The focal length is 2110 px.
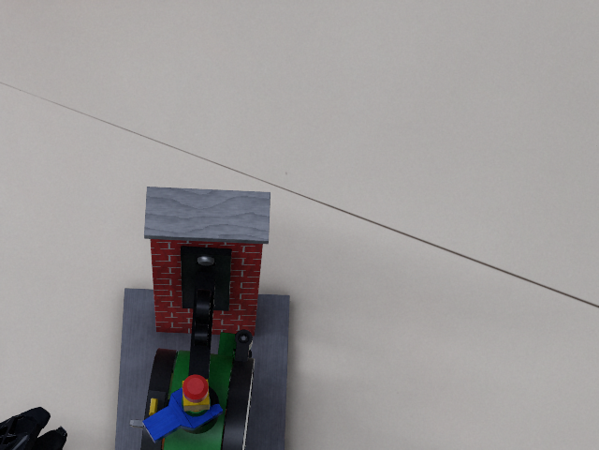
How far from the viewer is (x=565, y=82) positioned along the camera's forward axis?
1.505 metres

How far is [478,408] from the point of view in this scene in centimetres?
142.5

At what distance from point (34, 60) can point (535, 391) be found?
42.0cm

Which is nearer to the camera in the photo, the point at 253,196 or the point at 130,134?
the point at 253,196

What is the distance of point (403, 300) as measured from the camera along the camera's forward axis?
1447 millimetres

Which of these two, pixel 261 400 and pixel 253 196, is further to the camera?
pixel 261 400

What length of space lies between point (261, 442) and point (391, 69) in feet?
0.948

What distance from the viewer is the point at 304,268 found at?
1.451 meters

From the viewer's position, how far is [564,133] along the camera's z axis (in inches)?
58.76

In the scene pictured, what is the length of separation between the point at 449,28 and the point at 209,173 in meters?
0.205

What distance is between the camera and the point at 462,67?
1.505 metres

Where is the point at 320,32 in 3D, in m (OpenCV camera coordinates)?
(0.015, -0.137, 1.509)

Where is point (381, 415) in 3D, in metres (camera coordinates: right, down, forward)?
(0.055, 0.128, 1.421)

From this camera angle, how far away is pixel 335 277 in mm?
1450

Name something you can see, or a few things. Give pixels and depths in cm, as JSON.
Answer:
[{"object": "bracket", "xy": [204, 279], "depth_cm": 127.1}, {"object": "blue forked bar", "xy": [173, 418], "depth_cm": 123.2}, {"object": "round black-rimmed panel", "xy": [235, 431], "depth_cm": 126.3}]

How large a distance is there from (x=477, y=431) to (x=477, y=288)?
0.101m

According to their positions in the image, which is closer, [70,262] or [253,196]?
[253,196]

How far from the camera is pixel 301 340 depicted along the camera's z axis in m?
1.435
